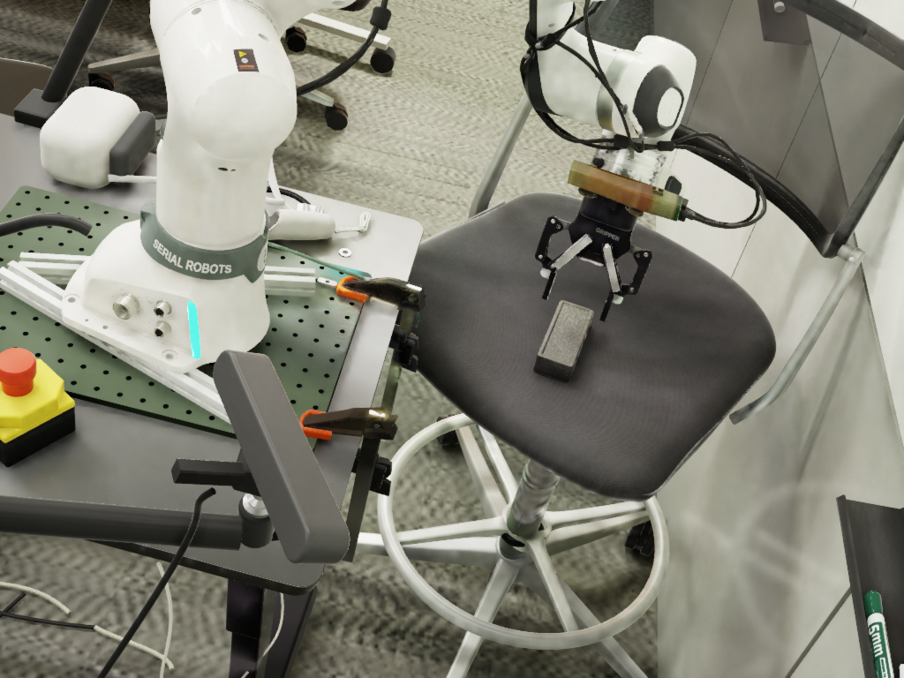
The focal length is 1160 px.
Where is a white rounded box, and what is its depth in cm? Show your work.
Location: (98, 145)
Edges: (40, 129), (153, 147)
Span in the image = sqrt((153 - 40)**2 + (147 - 129)**2) = 114 px
Physical span ~ 14.5 cm
Distance from the camera = focal length * physical span / span in the image = 1160 * 14.5 / 114 = 147.5 cm
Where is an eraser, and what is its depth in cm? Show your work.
Location: (569, 339)
Edges: (545, 333), (581, 348)
Span in the image = sqrt((581 - 545)**2 + (348 - 333)**2) = 39 px
Physical span ~ 5.1 cm
Distance from the camera = focal length * physical span / span in the image = 1160 * 5.1 / 39 = 151.7 cm
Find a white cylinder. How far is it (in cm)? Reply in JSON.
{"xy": [305, 230], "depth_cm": 145.6}
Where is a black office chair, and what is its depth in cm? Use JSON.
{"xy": [668, 410], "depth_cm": 147.9}
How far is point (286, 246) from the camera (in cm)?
146.6
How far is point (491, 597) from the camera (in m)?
1.98
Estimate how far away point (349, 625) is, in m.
2.05
